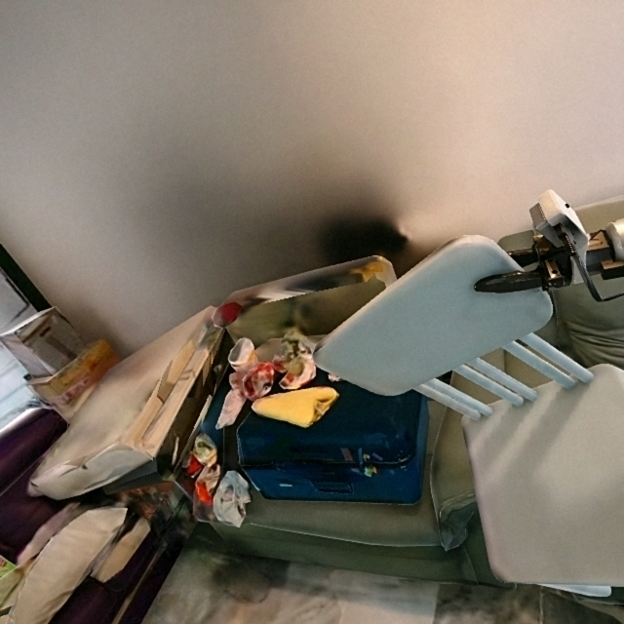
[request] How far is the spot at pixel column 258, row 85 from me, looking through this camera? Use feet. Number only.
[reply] 4.8
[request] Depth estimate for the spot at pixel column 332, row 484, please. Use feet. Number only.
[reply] 3.9
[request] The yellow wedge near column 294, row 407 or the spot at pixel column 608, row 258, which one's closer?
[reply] spot at pixel column 608, row 258
